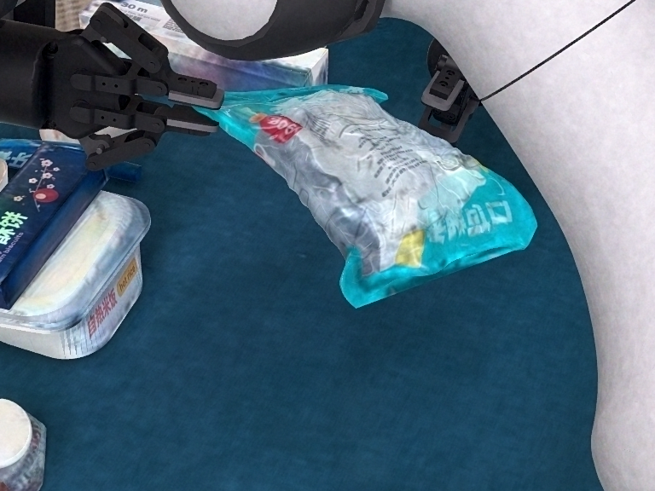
[request] What distance separates the surface at (609, 408) from the camera, in mm? Just the number.
[reply] 604
[request] In this picture, how far from the camera is the surface at (32, 209), in mm? Just the number.
[reply] 1091
[request] the camera and the surface at (1, 232) more than 2000 mm apart? True or false?
[reply] False.
[request] Which has the larger distance to the camera, the snack bag at (360, 184) or the white tub at (55, 312)?
[reply] white tub
[request] Does the surface at (636, 474) lie farther from the camera than the surface at (31, 346)? True or false?
[reply] False.
